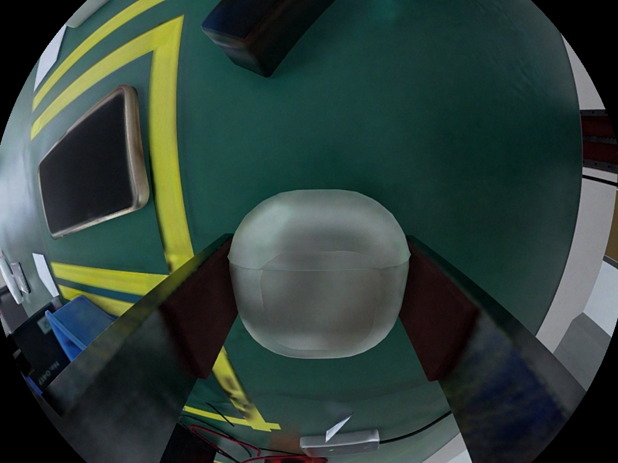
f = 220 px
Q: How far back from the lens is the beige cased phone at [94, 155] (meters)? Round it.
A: 0.09 m
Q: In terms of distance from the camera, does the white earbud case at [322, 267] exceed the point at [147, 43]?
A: no
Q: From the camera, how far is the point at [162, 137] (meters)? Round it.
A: 0.10 m
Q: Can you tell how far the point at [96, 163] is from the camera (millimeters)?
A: 94 mm
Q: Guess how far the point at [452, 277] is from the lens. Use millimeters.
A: 42 mm
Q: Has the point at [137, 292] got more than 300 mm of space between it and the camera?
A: no
